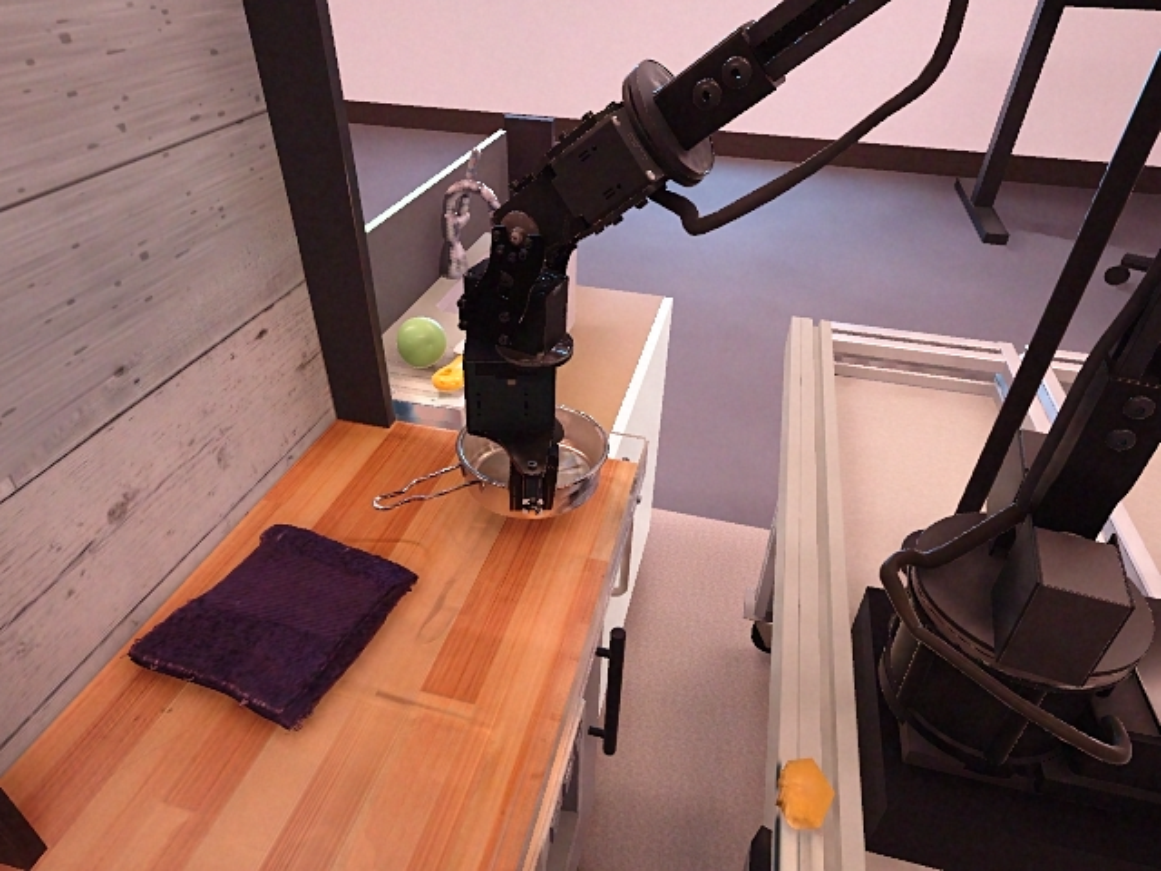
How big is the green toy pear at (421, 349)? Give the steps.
Actual size ≈ 4.0 cm
Endpoints: (421, 318), (421, 368)
Size in the image = 368 - 318 = 50 px
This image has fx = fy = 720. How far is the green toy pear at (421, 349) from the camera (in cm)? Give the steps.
Depth = focal length * actual size / size in the image = 720 * 4.0 / 50 = 57.6 cm
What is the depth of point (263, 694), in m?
0.36
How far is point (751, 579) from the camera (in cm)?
112.4
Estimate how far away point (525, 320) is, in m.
0.34
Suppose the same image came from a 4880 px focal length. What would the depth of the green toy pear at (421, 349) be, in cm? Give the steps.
Depth = focal length * actual size / size in the image = 4880 * 4.0 / 50 = 390.4 cm
